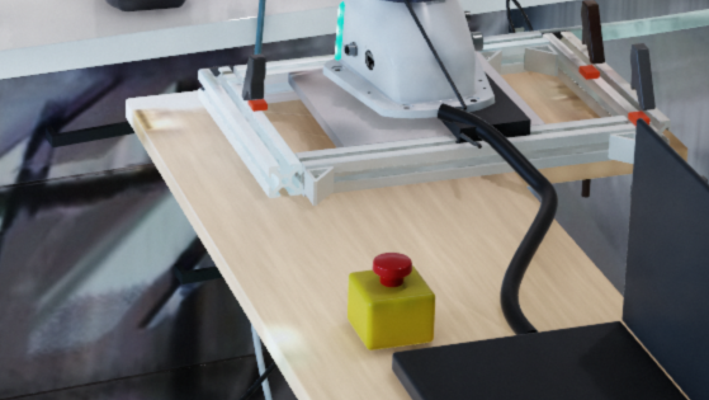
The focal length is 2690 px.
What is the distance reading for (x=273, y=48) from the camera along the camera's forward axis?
3.510 meters

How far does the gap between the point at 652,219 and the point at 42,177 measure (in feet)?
3.739

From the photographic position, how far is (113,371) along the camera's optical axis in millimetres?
3621

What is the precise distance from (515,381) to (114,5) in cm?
113.7

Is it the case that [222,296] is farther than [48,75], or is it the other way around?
[222,296]

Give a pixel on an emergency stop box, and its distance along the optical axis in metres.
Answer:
[393, 282], 2.632 metres

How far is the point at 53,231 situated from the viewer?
3500 millimetres

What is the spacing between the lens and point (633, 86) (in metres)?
3.062

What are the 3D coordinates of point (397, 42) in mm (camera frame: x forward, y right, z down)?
(3020, 49, -177)

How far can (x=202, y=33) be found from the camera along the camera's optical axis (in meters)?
3.453

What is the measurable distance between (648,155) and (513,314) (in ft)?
0.774

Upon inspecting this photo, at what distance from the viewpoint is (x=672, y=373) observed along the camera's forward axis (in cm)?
254.9

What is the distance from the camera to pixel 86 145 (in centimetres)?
346.7

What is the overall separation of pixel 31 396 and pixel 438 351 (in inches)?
44.45

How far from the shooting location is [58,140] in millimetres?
3411

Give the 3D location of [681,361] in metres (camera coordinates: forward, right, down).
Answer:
(2.525, 0.308, 0.151)

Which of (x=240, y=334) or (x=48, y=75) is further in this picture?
(x=240, y=334)

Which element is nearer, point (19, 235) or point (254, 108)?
point (254, 108)
